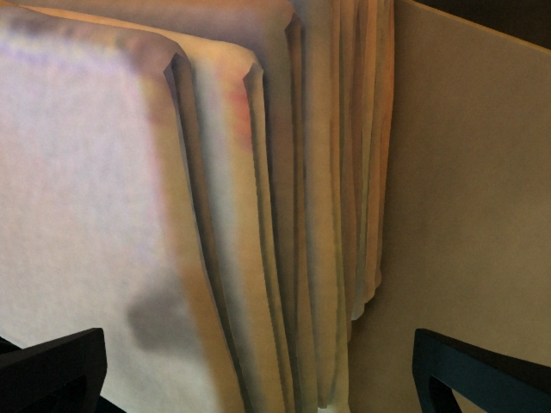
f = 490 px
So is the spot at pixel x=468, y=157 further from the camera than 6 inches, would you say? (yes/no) yes
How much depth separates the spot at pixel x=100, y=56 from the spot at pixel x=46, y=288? roughly 2.0 inches
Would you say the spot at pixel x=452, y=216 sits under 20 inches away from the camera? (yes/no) yes
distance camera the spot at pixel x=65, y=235 roughly 5.5 inches
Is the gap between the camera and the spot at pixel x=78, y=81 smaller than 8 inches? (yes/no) yes
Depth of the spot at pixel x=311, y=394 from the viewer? roughly 6.3 inches
